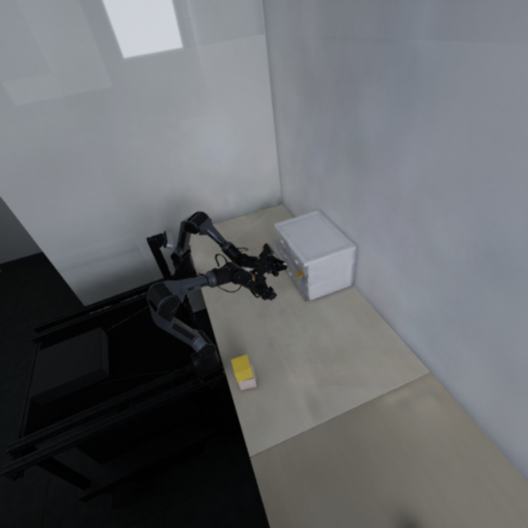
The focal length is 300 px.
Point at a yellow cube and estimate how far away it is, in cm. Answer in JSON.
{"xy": [239, 366], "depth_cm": 106.5}
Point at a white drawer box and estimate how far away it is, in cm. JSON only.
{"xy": [328, 271], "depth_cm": 133.8}
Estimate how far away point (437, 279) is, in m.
0.91
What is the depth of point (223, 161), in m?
1.81
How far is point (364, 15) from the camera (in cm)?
85.2
